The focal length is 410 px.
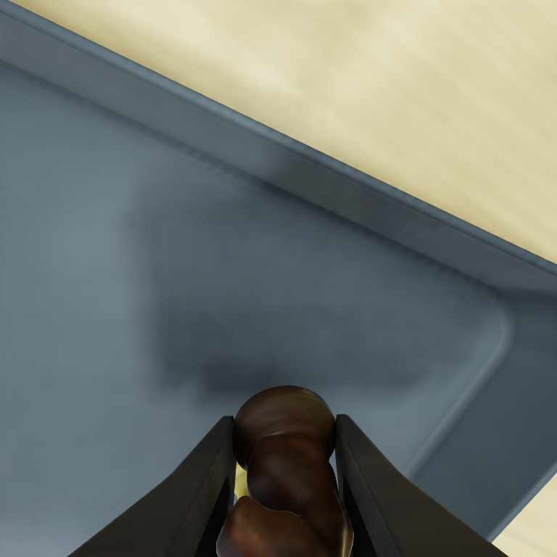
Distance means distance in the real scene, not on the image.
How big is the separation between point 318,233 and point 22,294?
9.6cm

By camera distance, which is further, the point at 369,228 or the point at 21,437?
the point at 21,437

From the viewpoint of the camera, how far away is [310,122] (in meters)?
0.12

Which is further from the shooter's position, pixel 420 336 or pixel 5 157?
pixel 420 336

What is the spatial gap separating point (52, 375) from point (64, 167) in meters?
0.07

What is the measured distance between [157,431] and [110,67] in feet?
0.40

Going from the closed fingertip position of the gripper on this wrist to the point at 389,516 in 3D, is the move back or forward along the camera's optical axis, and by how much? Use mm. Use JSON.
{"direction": "back", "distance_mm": 50}

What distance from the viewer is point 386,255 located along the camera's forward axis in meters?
0.13

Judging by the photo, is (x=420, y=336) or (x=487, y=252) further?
(x=420, y=336)

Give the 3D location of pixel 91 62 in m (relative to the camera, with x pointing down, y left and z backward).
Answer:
(-0.045, 0.039, -0.086)

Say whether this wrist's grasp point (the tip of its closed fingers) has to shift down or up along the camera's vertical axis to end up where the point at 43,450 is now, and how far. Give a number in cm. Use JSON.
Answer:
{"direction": "down", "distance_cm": 2.2}

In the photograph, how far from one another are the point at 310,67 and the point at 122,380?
116 mm

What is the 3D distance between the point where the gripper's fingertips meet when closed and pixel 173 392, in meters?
0.05

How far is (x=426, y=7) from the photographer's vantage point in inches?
4.14

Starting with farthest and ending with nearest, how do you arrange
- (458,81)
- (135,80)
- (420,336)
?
(420,336) → (458,81) → (135,80)

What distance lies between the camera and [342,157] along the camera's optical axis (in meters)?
0.12

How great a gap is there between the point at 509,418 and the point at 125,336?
0.13 m

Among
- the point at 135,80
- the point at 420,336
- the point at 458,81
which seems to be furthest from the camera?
the point at 420,336

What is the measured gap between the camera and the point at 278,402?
0.339 ft

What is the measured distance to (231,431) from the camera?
106mm

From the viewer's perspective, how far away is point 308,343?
0.455 ft

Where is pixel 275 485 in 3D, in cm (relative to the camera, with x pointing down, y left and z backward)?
(4.5, 0.1, -9.0)

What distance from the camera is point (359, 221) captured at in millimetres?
119

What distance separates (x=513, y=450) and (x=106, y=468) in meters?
0.15

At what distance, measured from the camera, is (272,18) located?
10.5 centimetres

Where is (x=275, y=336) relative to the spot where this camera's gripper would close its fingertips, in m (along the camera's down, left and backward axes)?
(-0.023, 0.003, -0.024)

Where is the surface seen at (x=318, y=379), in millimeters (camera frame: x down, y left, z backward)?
(36, -14, -144)
